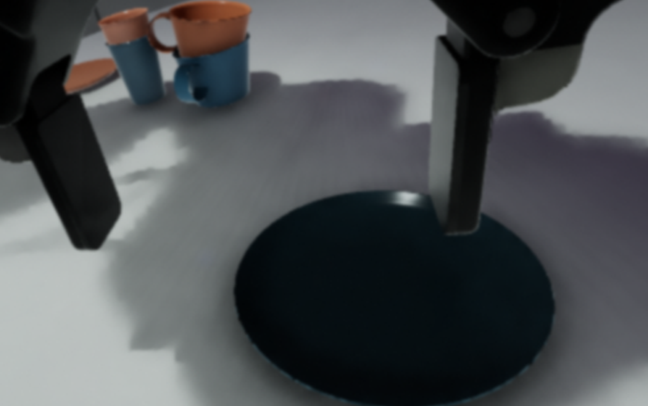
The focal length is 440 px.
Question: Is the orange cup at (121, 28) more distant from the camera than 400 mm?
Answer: no

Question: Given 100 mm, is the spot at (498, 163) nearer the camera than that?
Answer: no

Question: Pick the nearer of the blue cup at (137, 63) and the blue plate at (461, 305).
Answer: blue plate

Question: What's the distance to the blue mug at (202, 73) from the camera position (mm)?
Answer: 303

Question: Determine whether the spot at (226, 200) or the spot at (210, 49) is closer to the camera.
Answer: spot at (226, 200)

